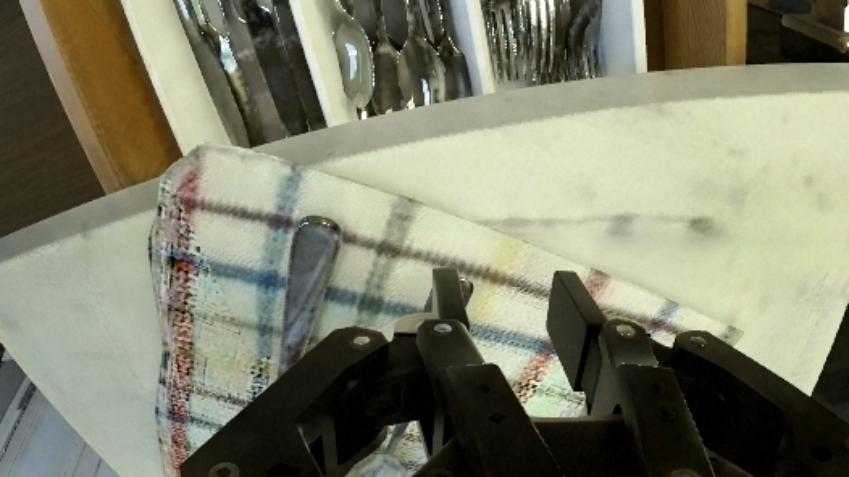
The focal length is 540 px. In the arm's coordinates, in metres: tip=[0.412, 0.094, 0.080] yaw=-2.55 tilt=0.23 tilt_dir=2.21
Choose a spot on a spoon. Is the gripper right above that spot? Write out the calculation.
Spoon: at (420, 95)
Going straight down, the gripper lands at: (486, 217)
Gap right in the picture ≈ -0.024 m
Gap up in the picture ≈ 0.000 m
Picture right, in the arm's axes = (cos(yaw), sin(yaw)) = (cos(-2.55), sin(-2.55)) = (-0.830, -0.558)
Picture up, in the arm's axes = (-sin(yaw), cos(yaw)) = (0.558, -0.830)
Move = gap right × picture right + gap up × picture up = -0.024 × (-0.830, -0.558) + 0.000 × (0.558, -0.830) = (0.020, 0.013) m
New position = tip + move = (0.412, 0.094) + (0.020, 0.013) = (0.432, 0.107) m
Distance to move = √(0.020² + 0.013²) = 0.024 m
Lined up (within 0.02 m)? 0.024 ≥ 0.02, so no
